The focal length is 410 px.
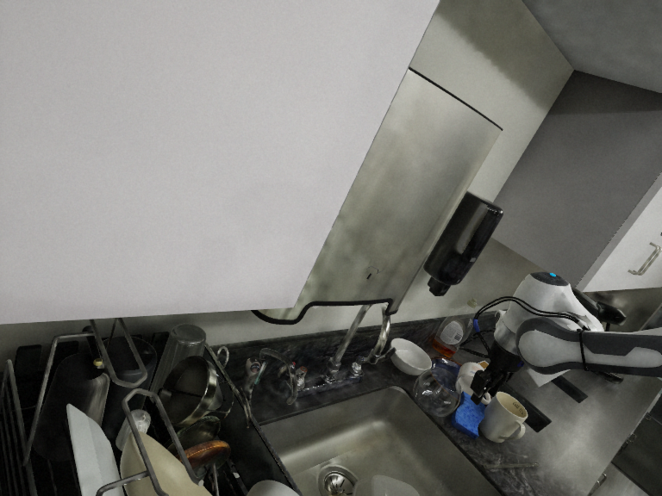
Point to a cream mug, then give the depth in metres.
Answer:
[503,420], 1.083 metres

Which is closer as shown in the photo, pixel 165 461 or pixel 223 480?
pixel 165 461

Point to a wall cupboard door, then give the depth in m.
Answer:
(636, 238), 1.105 m

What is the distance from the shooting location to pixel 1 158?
0.187m

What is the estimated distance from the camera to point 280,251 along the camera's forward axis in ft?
1.074

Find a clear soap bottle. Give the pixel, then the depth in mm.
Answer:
(464,321), 1393 mm

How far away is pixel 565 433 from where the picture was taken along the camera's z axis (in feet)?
4.344

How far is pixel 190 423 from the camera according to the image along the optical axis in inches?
22.09

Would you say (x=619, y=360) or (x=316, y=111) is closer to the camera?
(x=316, y=111)

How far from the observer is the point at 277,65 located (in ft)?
0.791

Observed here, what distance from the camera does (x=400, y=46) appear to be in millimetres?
288

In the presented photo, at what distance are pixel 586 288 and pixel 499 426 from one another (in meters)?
0.428

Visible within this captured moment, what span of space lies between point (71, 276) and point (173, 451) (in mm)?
445

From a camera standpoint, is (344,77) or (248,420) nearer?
(344,77)

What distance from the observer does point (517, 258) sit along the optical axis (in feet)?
5.334

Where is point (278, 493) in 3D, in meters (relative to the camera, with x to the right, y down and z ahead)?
(-0.065, 0.309, 0.516)

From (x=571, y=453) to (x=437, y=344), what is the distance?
49.1 cm

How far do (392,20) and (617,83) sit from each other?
1.046 meters

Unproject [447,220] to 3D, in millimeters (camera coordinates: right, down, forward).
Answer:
(204, -48, 719)

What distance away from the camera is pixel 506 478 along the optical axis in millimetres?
1008

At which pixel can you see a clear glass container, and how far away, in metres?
(435, 387), 1.071 metres
